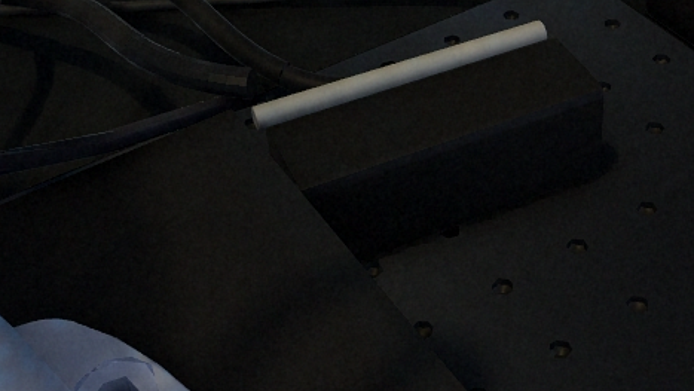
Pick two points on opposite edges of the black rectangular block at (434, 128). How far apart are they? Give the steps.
True size ≈ 4.8 cm
Endpoints: (413, 58), (463, 222)
Apparent size = √((463 − 413)² + (222 − 58)²) = 171 px
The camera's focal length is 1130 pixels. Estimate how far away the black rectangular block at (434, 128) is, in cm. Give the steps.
Depth = focal length × true size / apparent size = 1130 × 4.8 / 171 = 31.7 cm
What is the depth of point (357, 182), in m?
0.29
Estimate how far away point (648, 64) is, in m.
0.38
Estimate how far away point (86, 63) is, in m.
0.41
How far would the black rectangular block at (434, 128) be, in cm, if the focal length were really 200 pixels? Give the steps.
Depth = focal length × true size / apparent size = 200 × 4.8 / 171 = 5.6 cm
